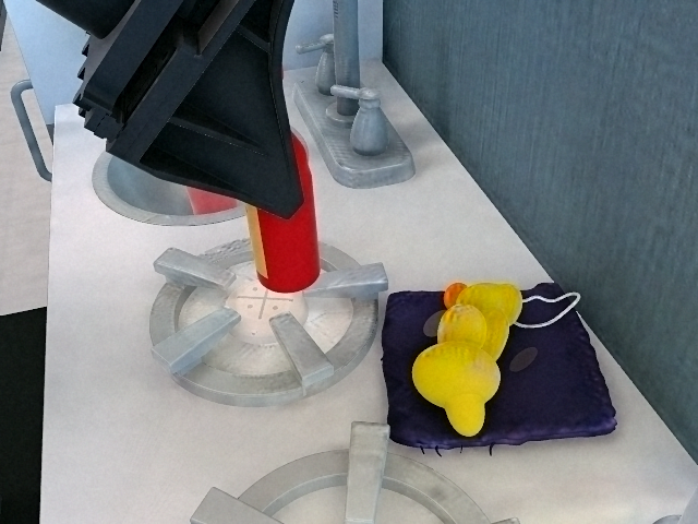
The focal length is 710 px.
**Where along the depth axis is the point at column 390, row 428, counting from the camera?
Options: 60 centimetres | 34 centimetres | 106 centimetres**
34 centimetres

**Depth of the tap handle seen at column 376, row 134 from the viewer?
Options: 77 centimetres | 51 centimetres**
51 centimetres

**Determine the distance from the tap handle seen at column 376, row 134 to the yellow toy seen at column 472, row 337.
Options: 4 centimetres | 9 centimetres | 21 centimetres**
21 centimetres

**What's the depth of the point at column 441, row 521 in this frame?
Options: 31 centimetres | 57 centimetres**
31 centimetres

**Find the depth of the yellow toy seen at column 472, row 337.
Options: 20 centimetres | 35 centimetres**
35 centimetres

